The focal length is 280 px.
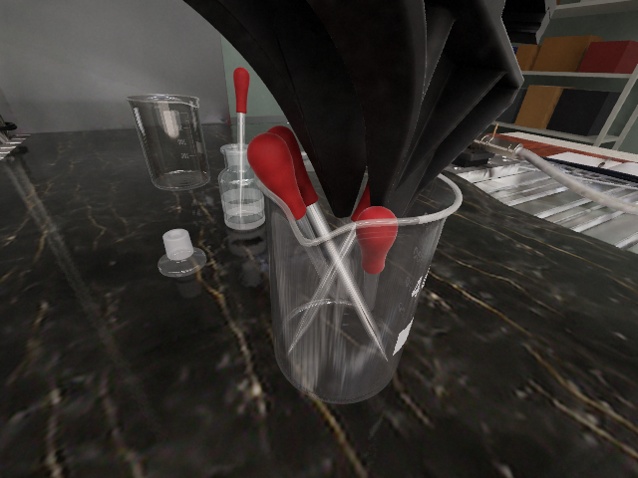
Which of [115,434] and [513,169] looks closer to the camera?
[115,434]

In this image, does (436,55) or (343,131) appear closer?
(436,55)

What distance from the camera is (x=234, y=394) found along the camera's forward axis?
0.483 ft

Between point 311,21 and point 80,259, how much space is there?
0.271 meters

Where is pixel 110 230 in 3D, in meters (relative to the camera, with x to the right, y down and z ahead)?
(-0.214, -0.009, 0.283)

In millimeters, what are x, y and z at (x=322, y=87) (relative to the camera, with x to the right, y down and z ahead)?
(1, -55, 101)

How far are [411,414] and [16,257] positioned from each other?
0.333 metres

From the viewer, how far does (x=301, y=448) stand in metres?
0.128

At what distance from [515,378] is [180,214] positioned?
1.098 ft

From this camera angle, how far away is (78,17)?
599mm

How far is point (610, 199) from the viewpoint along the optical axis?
1.177 feet

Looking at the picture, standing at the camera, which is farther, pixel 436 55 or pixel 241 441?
pixel 241 441

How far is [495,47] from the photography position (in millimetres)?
68

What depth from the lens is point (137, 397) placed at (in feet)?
0.472

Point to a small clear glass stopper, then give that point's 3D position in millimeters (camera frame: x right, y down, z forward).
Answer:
(184,261), at (-111, 19, 229)

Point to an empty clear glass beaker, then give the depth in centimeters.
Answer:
[176,114], 32.9 centimeters

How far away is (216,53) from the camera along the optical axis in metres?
0.744

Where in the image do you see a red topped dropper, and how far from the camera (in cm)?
(242, 85), 24.7 cm

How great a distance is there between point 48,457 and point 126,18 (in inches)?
33.63

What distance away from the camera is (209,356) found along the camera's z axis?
0.166 meters
